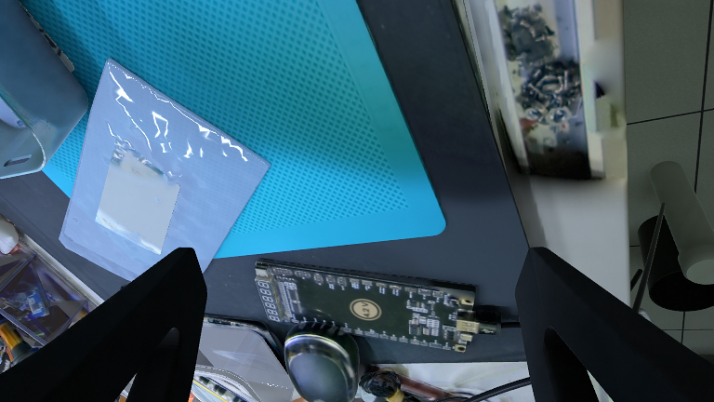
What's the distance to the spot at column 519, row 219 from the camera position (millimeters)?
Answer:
223 millimeters or so.
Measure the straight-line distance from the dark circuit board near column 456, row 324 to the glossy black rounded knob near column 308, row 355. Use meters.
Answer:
Approximately 0.111 meters.
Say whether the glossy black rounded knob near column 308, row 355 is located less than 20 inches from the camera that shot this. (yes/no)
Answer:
yes
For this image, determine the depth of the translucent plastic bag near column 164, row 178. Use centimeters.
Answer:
24.7 centimeters.
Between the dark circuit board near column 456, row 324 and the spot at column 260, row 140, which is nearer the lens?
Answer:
The spot at column 260, row 140, I think.
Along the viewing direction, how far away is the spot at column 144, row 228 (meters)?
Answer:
The camera is 0.282 meters from the spot at column 144, row 228.
